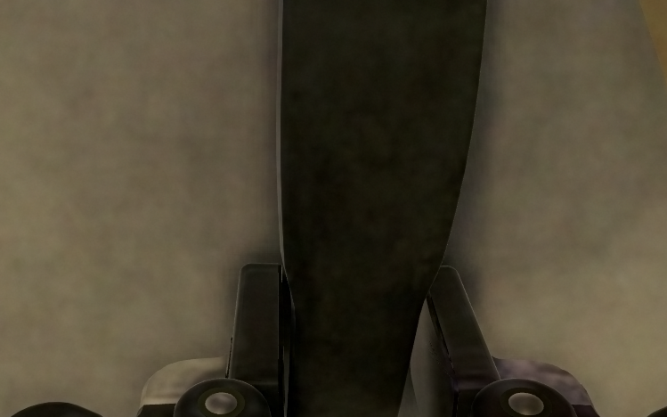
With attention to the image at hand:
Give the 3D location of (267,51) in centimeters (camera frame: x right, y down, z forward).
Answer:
(-1.0, -2.5, 13.1)

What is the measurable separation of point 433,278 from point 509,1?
0.145 feet

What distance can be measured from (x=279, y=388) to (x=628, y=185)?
0.071 m

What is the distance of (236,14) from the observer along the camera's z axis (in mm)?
129

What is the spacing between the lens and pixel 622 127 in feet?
0.456

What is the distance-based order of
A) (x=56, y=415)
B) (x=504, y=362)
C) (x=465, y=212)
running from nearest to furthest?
(x=56, y=415) → (x=504, y=362) → (x=465, y=212)

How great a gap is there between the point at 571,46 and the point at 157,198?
71 mm

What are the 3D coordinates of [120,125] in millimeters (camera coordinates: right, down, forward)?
(-35, -14, 135)

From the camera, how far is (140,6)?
128mm

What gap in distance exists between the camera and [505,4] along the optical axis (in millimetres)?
130

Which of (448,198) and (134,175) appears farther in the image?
(134,175)

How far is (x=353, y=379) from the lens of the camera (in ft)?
0.418

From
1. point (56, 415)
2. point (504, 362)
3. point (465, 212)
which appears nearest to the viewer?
point (56, 415)

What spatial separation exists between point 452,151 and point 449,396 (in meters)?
0.033

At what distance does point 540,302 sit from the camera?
0.496ft

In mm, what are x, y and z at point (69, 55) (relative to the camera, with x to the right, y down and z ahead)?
(-42, -24, 130)

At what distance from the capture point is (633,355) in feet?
0.513

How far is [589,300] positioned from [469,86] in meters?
0.060

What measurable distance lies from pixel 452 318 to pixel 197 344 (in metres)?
0.050

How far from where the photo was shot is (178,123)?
5.33 inches

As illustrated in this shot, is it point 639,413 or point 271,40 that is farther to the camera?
point 639,413

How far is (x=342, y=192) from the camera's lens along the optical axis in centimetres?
11.1

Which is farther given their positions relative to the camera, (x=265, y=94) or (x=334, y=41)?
(x=265, y=94)
